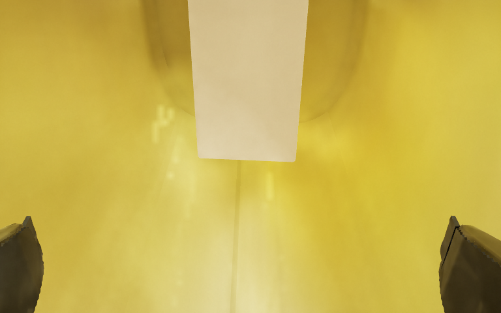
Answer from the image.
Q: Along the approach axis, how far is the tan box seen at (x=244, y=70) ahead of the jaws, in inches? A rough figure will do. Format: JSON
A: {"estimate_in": 6}
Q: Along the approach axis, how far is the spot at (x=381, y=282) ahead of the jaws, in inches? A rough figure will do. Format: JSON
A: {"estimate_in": 4}
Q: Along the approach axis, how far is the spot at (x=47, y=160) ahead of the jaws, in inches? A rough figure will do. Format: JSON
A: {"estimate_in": 4}
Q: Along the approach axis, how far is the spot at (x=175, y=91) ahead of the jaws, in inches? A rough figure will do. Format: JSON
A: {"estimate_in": 12}
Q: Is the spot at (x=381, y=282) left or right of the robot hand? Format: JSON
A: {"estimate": "right"}
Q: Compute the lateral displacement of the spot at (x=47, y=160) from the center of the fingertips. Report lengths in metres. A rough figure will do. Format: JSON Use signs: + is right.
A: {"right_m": -0.09}
